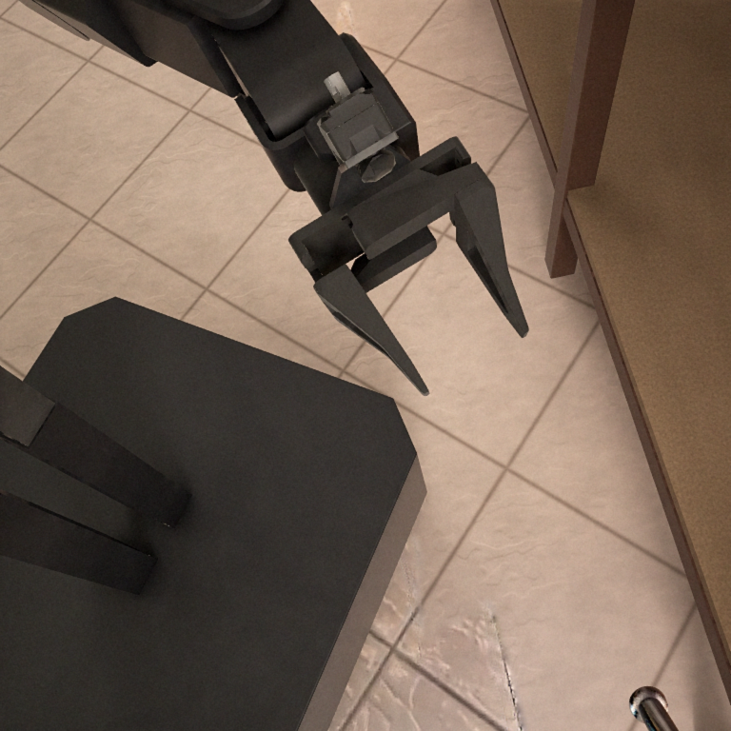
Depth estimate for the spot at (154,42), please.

Roughly 19.4 in from the viewpoint.

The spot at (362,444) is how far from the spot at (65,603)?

Estimated: 17.5 in.

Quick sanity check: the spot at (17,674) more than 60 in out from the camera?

No.

